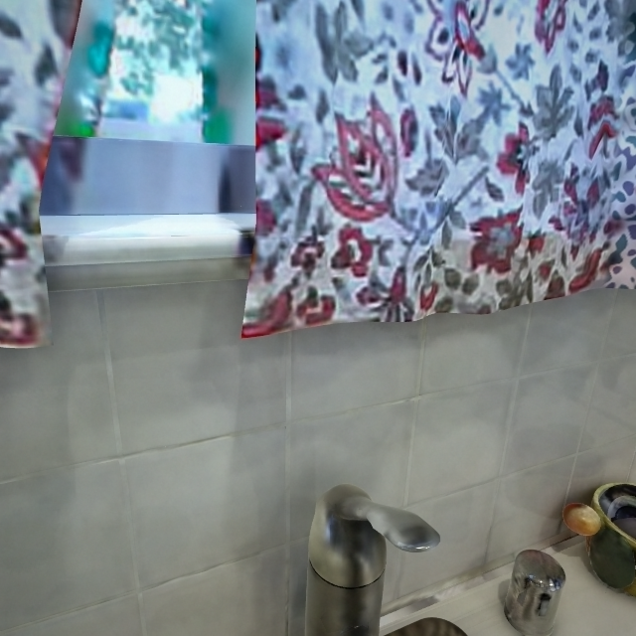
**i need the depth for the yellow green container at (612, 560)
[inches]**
approx. 17.3 inches

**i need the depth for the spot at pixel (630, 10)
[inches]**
approx. 10.9 inches

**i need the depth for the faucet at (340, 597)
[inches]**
approx. 10.7 inches

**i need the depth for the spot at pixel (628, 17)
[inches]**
approx. 10.9 inches

